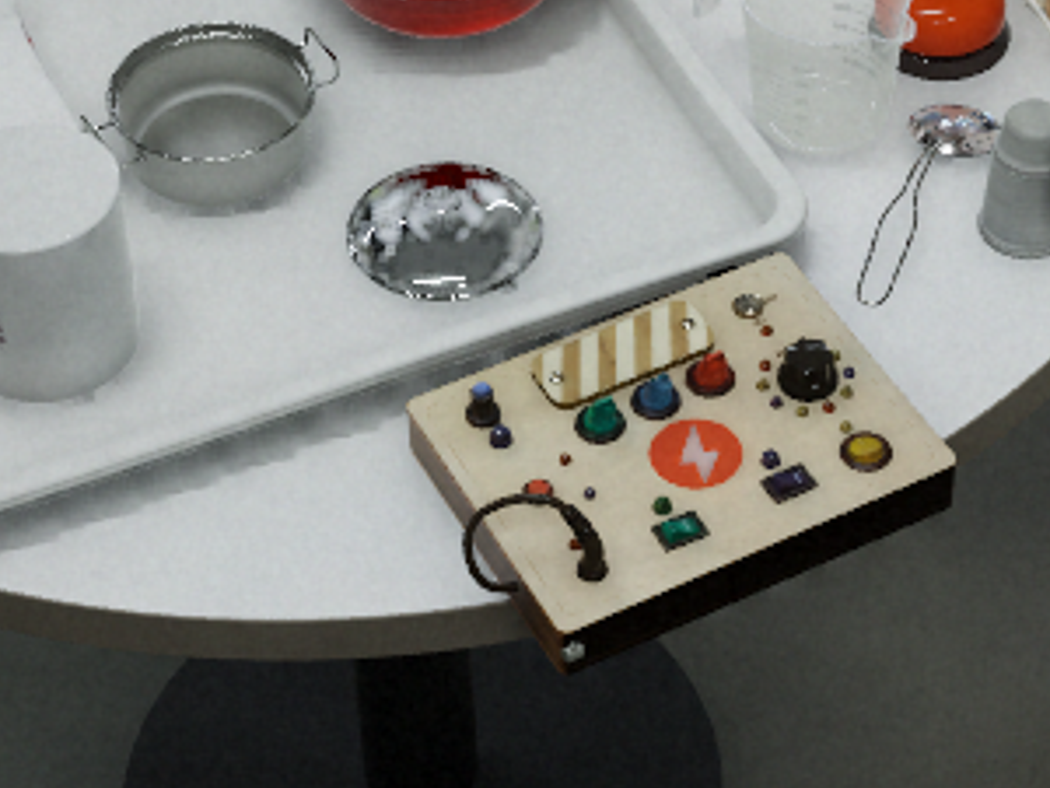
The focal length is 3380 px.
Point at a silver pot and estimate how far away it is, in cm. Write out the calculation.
Position in the image: (239, 145)
Opposite edges: (139, 45), (300, 160)
Apparent size = √((300 − 139)² + (160 − 45)²) = 198 px
Actual size ≈ 10.1 cm
Distance = focal length × actual size ÷ apparent size = 3380 × 10.1 ÷ 198 = 172.4 cm
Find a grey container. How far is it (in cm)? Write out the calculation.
Position in the image: (1030, 141)
Opposite edges: (1025, 98), (1025, 259)
Apparent size = 259 − 98 = 161 px
Actual size ≈ 7.9 cm
Distance = focal length × actual size ÷ apparent size = 3380 × 7.9 ÷ 161 = 165.9 cm
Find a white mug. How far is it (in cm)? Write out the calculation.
Position in the image: (71, 302)
Opposite edges: (16, 126), (56, 402)
Apparent size = √((56 − 16)² + (402 − 126)²) = 279 px
Actual size ≈ 12.4 cm
Distance = focal length × actual size ÷ apparent size = 3380 × 12.4 ÷ 279 = 150.2 cm
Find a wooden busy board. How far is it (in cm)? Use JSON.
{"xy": [684, 481], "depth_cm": 144.5}
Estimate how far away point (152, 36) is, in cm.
170.3
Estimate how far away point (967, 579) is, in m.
2.39
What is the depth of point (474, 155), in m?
1.64
